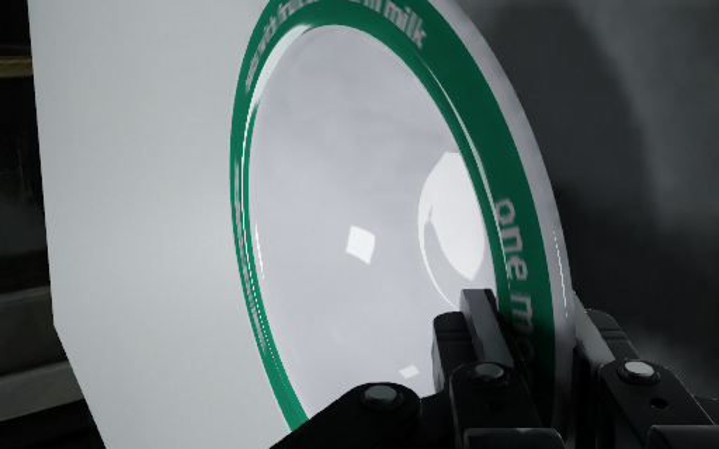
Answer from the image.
The photo places the spot at 433,111 at a depth of twenty-two centimetres.
The direct distance between the spot at 433,111 and the spot at 549,3 works out to four centimetres.
Comparing the spot at 684,274 with the spot at 299,223, the nearer to the camera is the spot at 684,274.
The z-distance from the camera to the spot at 405,442 is eleven centimetres.
The Euclidean distance from the spot at 214,261 to the spot at 299,223 measures nineteen centimetres.
In terms of distance to the camera, between the spot at 214,261 and the spot at 549,3 the larger belongs to the spot at 214,261.
